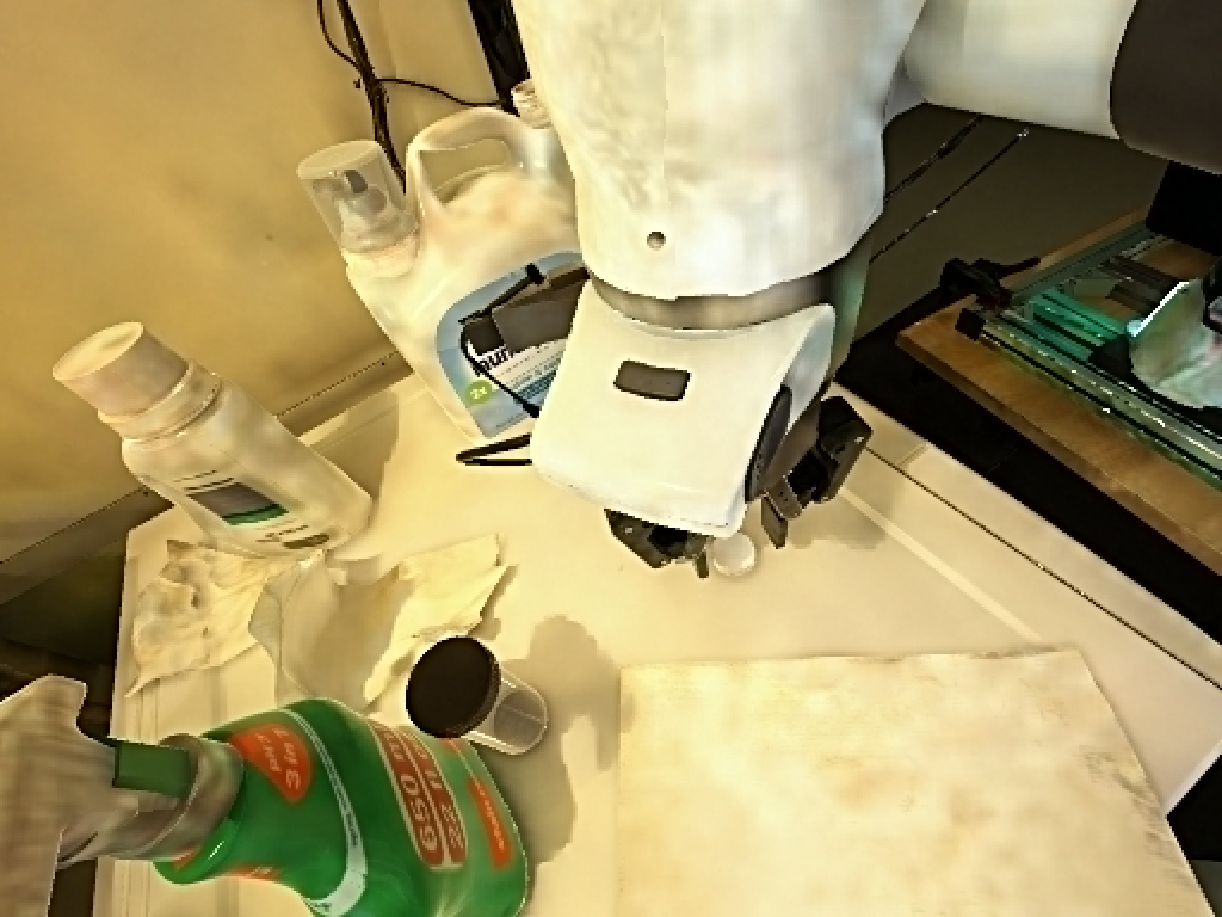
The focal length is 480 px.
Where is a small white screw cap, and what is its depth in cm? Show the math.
Location: (724, 557)
Edge pixels: (711, 554), (756, 554)
Size in the image = 756 − 711 = 45 px
Physical size ≈ 3.4 cm
Depth = focal length × physical size ÷ size in the image = 480 × 3.4 ÷ 45 = 36.3 cm
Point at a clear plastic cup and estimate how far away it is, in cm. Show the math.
Location: (366, 173)
Edge pixels: (322, 215), (395, 178)
Size in the image = √((395 − 322)² + (215 − 178)²) = 82 px
Physical size ≈ 5.9 cm
Depth = focal length × physical size ÷ size in the image = 480 × 5.9 ÷ 82 = 34.5 cm
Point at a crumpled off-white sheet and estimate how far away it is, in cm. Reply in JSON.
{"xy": [409, 617], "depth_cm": 40.1}
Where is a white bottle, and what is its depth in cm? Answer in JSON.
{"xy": [192, 433], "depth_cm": 34.3}
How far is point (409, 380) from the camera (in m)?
0.605
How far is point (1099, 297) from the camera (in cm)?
74.1
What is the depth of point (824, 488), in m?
0.266
